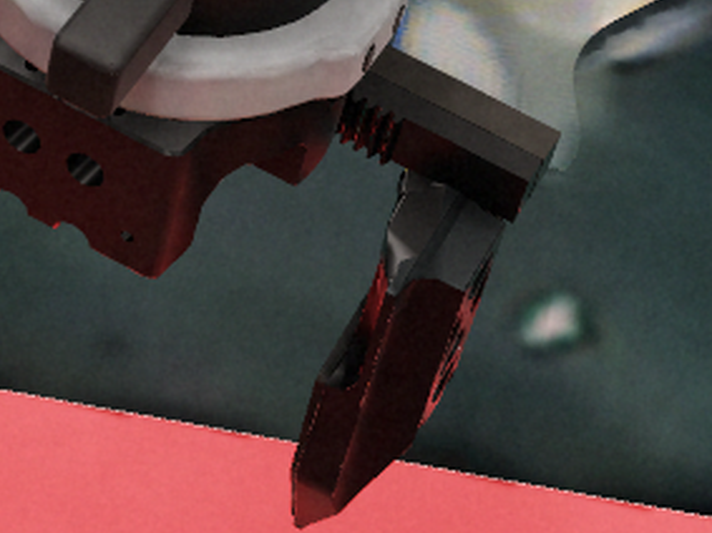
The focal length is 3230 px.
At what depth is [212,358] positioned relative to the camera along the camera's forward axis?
0.678 meters

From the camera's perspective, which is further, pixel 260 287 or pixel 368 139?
pixel 260 287

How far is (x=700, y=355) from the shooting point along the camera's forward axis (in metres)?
0.698

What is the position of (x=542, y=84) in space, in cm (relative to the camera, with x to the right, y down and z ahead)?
(4.4, -4.3, 76.4)

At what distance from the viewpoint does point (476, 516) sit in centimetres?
63.6

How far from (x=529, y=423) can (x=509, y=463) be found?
14 millimetres

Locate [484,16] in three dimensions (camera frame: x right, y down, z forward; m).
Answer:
(0.031, -0.060, 0.781)

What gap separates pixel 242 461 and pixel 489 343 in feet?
0.254

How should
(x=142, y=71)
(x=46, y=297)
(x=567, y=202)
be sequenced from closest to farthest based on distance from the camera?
(x=142, y=71), (x=46, y=297), (x=567, y=202)

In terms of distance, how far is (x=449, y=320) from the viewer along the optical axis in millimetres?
463

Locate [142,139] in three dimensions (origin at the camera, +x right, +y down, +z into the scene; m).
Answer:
(-0.028, -0.017, 0.430)

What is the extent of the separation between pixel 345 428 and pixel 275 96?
0.223 feet

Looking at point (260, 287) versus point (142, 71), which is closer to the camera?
point (142, 71)

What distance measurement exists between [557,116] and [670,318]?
7.1cm

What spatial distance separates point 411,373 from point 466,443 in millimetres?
195

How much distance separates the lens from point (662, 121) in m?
0.761

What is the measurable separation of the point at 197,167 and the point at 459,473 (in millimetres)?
218

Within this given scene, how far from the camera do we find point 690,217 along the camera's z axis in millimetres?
735

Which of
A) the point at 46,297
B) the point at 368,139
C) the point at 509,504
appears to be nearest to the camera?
the point at 368,139

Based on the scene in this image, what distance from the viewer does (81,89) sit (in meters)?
0.404

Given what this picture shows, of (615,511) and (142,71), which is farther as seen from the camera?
(615,511)

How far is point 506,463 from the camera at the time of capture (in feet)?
2.180

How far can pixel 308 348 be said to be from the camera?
684mm
